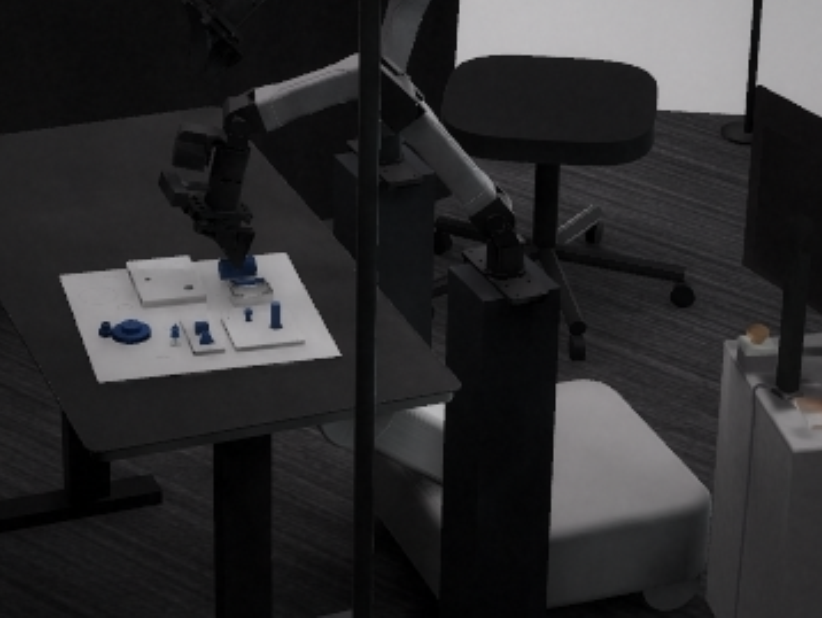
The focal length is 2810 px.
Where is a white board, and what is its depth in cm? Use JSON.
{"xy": [297, 338], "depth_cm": 441.4}
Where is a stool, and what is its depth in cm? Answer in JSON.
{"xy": [506, 106], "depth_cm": 601.7}
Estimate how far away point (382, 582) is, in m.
5.183
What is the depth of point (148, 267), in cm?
463.3
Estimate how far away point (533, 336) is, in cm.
464.3
